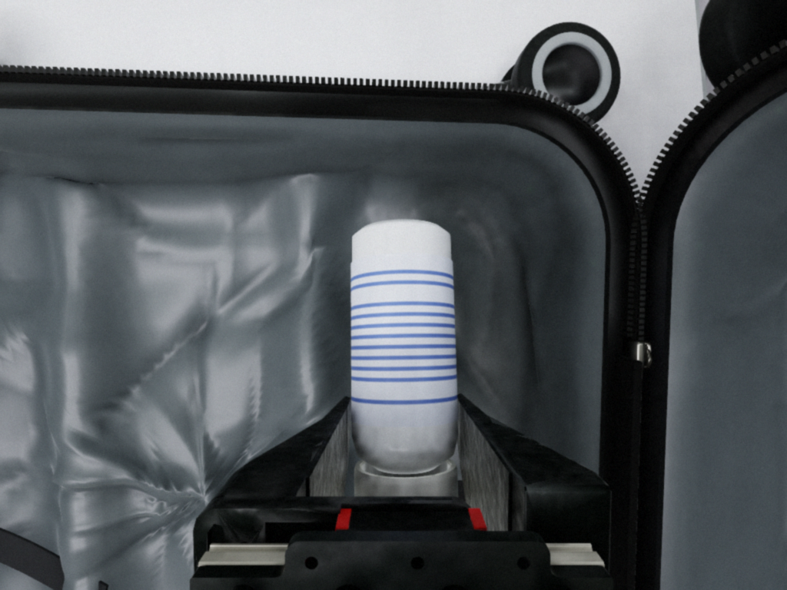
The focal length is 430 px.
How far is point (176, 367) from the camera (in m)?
0.249
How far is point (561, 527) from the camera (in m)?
0.099
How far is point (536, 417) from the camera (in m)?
0.233
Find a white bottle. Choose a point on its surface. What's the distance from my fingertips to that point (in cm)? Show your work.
Where the fingertips would meet: at (404, 430), depth: about 17.7 cm
White bottle: at (418, 388), depth: about 15.1 cm
Ahead = object depth - fingertip depth = 15.1 - 17.7 = -2.6 cm
Right of the fingertips: about 0.4 cm
Down from the fingertips: about -2.3 cm
Distance = sqrt(ahead^2 + right^2 + down^2) = sqrt((-2.6)^2 + 0.4^2 + (-2.3)^2) = 3.5 cm
